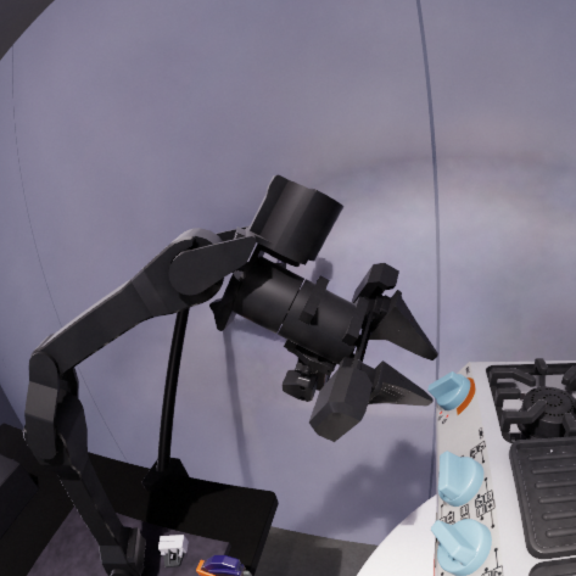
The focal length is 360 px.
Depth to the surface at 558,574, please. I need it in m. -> 0.115
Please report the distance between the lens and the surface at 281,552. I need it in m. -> 1.448
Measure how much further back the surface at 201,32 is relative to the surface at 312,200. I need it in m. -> 0.601
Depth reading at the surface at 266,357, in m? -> 1.186
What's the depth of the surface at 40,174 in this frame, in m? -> 1.370
